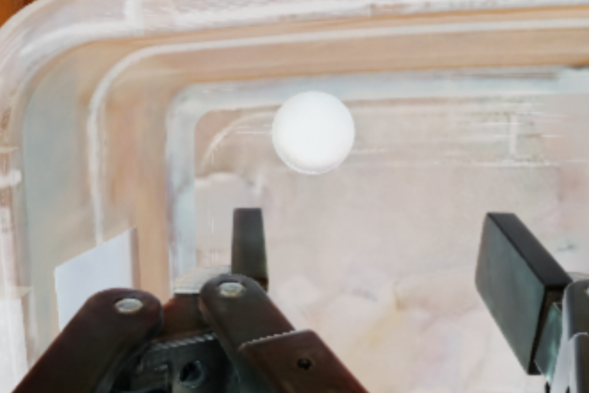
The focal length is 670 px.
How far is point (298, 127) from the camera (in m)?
0.28
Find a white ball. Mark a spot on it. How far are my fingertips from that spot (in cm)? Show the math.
Where the fingertips would meet: pixel (364, 240), depth ≈ 17.2 cm
White ball: pixel (303, 123), depth ≈ 27.6 cm
Forward = object depth - fingertip depth = 27.6 - 17.2 = 10.4 cm
Right of the fingertips ≈ -0.6 cm
Down from the fingertips ≈ -4.0 cm
Straight-line distance = sqrt(forward^2 + right^2 + down^2) = sqrt(10.4^2 + (-0.6)^2 + (-4.0)^2) = 11.2 cm
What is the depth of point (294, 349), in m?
0.10
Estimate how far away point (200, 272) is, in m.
0.14
